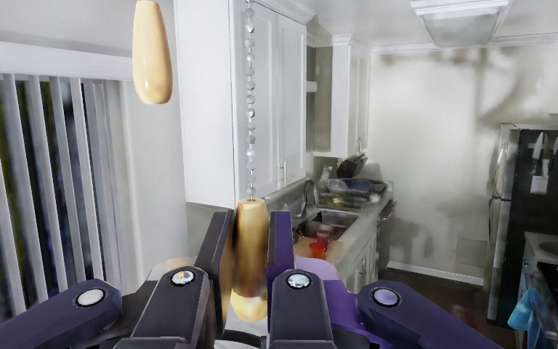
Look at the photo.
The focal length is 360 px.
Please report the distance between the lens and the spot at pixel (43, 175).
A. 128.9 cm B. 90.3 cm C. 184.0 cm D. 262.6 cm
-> A
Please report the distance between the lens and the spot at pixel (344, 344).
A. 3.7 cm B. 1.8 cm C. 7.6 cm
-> C
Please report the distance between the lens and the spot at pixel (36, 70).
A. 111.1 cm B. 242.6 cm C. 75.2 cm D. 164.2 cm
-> A
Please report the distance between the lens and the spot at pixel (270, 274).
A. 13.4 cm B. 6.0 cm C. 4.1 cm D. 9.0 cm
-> D
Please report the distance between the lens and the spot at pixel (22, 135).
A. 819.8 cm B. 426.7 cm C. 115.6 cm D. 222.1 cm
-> C
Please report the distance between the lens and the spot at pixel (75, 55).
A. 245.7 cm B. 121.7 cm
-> B
